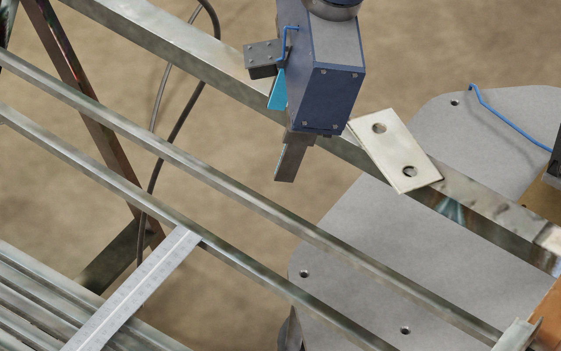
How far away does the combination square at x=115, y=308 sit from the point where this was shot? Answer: The camera is 1.44 metres from the combination square at x=115, y=308.
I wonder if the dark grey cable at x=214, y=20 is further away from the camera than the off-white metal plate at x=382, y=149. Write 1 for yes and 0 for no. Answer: 1
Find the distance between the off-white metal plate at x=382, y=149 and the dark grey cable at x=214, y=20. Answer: approx 0.35 metres
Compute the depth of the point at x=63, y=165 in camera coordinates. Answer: The depth is 2.73 metres.
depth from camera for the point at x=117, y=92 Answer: Somewhere near 2.84 metres.
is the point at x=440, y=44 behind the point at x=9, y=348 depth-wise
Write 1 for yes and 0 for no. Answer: 1
